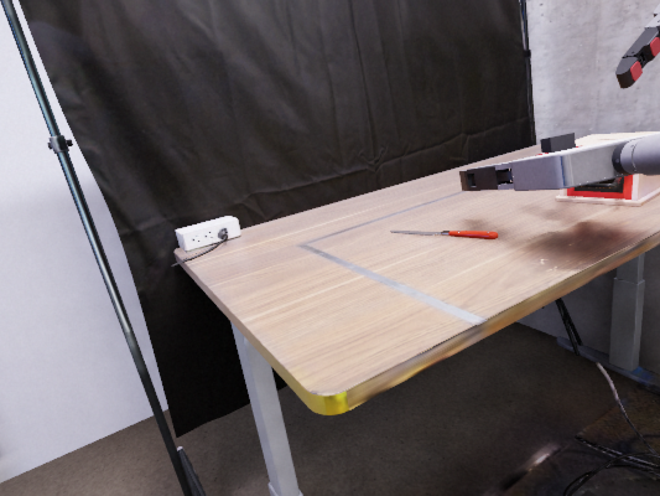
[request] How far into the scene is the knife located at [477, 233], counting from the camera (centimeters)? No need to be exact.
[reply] around 76 cm
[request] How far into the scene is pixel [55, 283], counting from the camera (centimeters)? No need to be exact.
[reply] around 152 cm
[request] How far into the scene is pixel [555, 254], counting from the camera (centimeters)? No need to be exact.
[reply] around 65 cm
